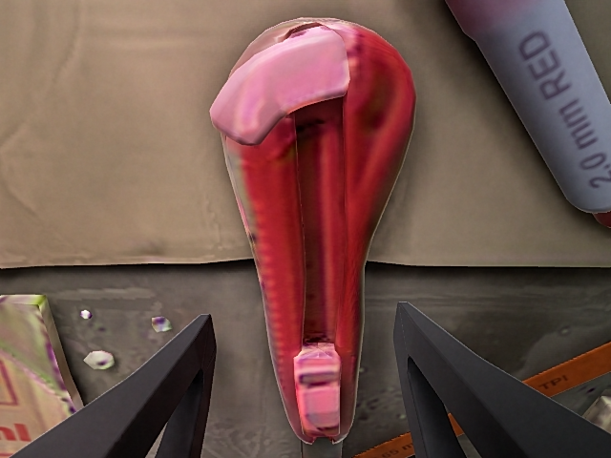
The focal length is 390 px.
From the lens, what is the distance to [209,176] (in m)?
0.101

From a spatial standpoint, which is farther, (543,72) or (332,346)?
(332,346)

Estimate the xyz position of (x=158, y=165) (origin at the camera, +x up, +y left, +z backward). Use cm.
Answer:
(1.6, 3.8, -9.9)

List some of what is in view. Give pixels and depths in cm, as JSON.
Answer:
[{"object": "red utility knife", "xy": [321, 232], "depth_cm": 10.3}]

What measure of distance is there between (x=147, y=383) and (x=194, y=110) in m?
0.061

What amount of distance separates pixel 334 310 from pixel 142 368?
0.059 metres

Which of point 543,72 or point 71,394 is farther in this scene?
point 71,394

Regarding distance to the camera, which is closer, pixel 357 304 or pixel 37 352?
pixel 357 304

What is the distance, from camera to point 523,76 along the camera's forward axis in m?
0.079

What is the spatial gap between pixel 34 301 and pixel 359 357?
4.17 inches

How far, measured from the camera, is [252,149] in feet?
0.276

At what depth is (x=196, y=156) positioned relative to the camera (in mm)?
98

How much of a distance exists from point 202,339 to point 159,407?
2.7 centimetres

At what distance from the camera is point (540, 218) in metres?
0.106

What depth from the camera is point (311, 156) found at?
9.1 cm

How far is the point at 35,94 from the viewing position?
91mm

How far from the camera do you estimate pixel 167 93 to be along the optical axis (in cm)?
9.0

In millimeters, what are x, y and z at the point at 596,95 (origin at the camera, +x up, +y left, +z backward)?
(28, -60, -80)
